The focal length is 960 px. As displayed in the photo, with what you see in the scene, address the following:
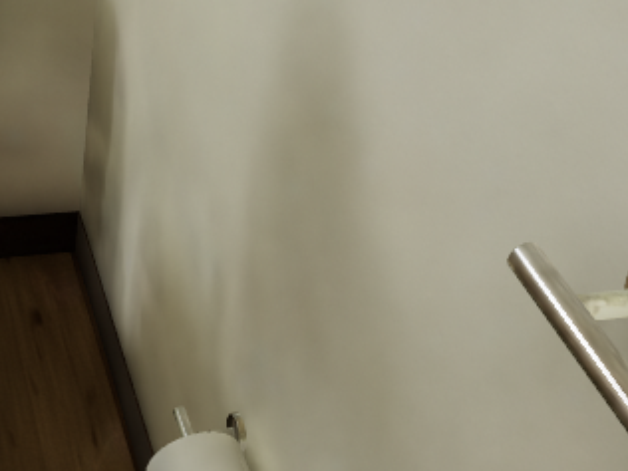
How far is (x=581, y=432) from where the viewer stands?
0.60 meters

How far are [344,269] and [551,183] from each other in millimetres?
295

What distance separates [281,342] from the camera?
1020 millimetres

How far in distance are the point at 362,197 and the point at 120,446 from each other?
1035 mm

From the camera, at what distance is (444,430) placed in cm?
73.7

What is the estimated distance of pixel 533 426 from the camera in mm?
638

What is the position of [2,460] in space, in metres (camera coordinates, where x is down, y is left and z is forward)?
(0.393, 0.543, 1.610)

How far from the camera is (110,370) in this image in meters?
1.82

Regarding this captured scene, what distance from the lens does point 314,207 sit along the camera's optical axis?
0.92 m

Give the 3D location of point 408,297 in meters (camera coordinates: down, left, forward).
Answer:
(0.049, -0.073, 0.770)

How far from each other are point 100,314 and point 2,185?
0.33m

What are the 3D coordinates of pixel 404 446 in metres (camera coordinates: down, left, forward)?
(0.174, -0.073, 0.795)

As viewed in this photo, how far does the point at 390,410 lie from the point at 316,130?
0.27 meters

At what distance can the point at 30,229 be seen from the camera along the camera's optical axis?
1.96m

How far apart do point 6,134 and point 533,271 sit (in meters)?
1.48

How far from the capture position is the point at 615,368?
45.9 centimetres

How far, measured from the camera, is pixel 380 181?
0.80 metres
